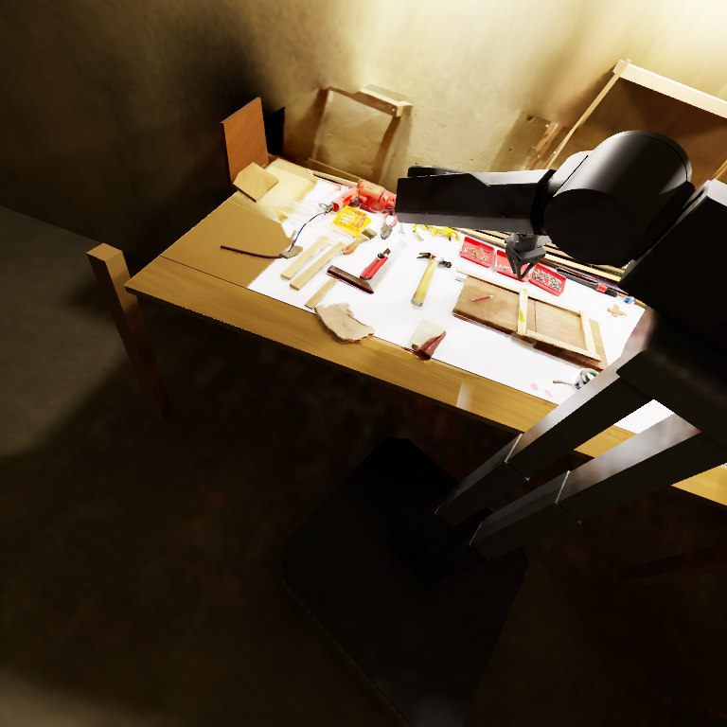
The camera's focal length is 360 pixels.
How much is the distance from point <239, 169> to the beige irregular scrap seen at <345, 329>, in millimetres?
730 mm

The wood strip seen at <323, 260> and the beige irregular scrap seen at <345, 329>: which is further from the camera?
The wood strip

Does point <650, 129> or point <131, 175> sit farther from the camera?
Point <131, 175>

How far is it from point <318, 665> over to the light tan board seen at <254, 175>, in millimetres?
1526 mm

